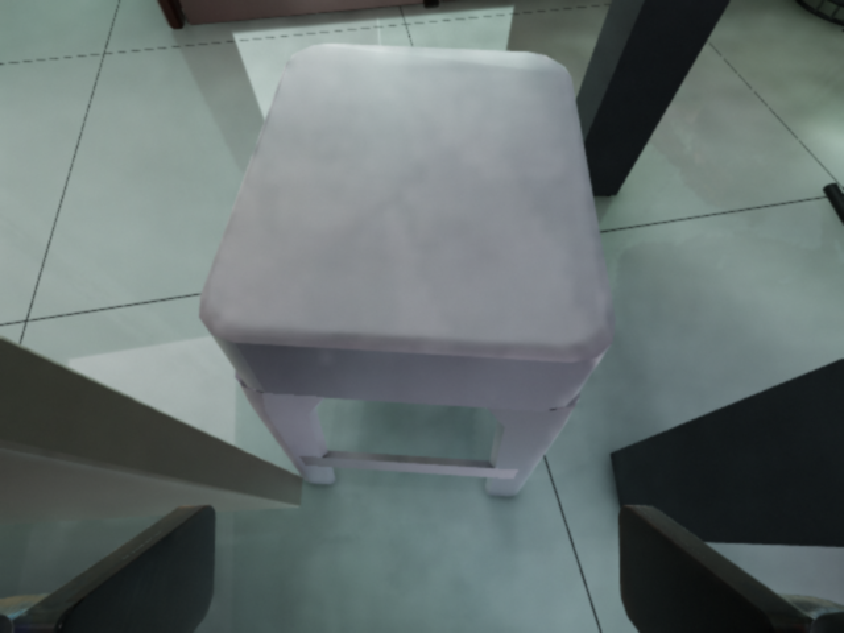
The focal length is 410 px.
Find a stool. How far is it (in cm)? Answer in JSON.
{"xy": [410, 210], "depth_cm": 27.5}
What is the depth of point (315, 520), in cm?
55.8
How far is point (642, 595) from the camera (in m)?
0.076
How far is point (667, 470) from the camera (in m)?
0.454
